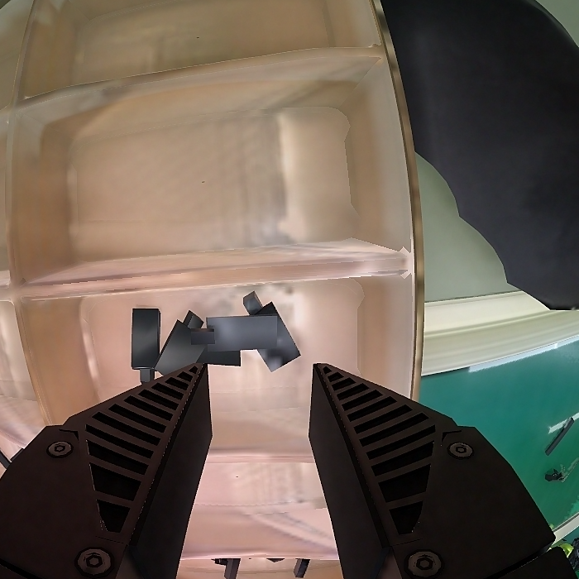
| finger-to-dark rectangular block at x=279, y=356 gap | 51 mm |
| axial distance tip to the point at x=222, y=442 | 29 mm |
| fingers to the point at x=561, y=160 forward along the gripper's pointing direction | 17 mm |
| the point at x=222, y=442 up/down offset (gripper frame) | down by 38 mm |
